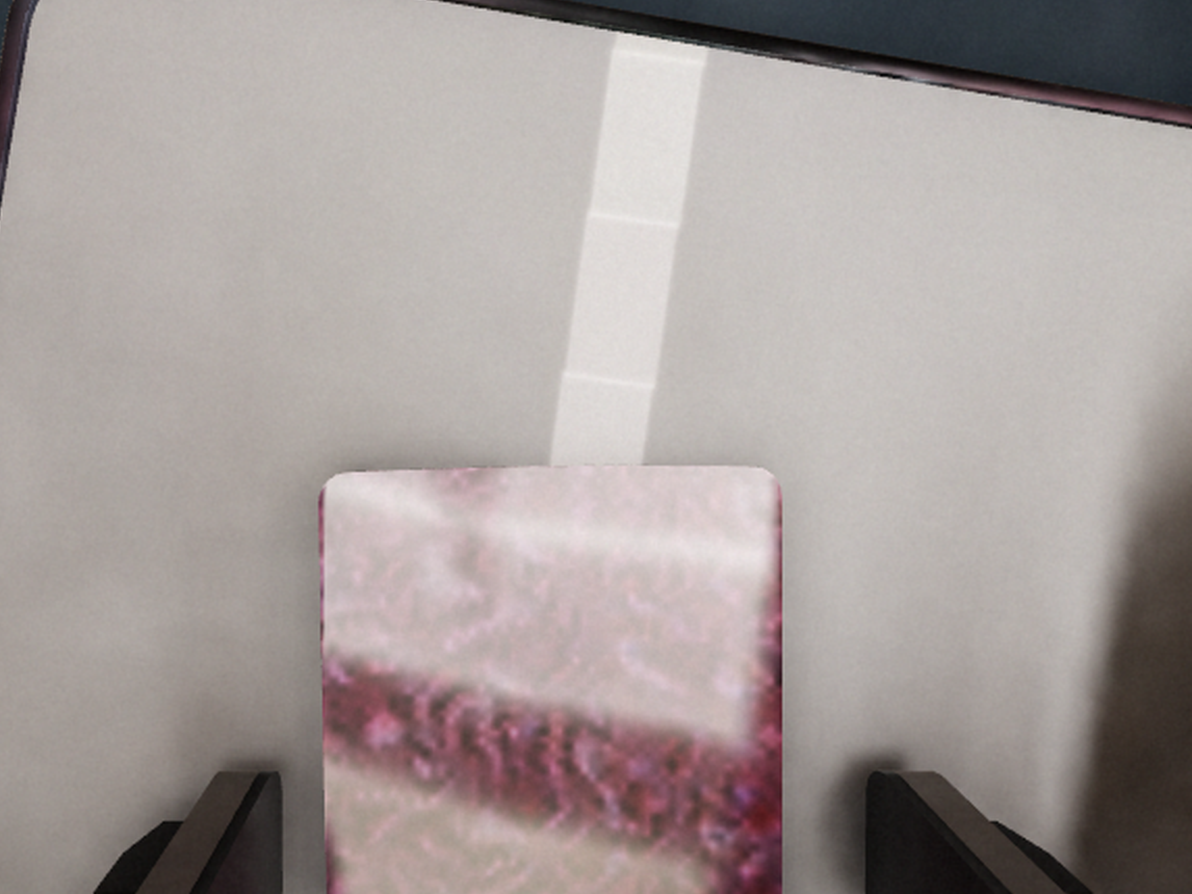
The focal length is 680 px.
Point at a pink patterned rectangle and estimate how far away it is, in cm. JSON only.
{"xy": [596, 658], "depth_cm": 8.6}
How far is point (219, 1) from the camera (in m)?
0.086
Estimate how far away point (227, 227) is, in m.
0.086
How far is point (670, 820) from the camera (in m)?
0.085
